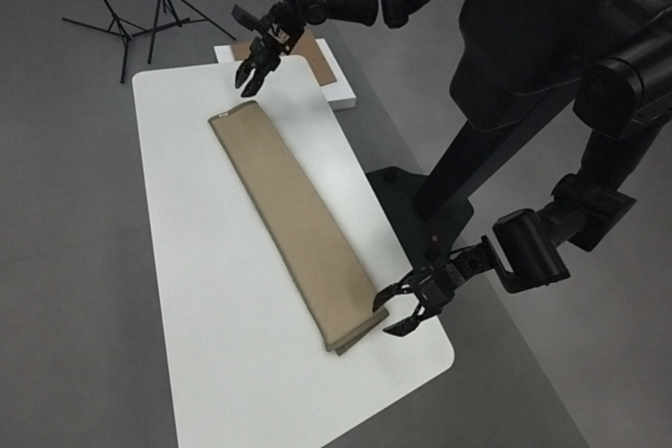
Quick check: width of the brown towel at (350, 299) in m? 0.17
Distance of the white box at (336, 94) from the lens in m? 1.95
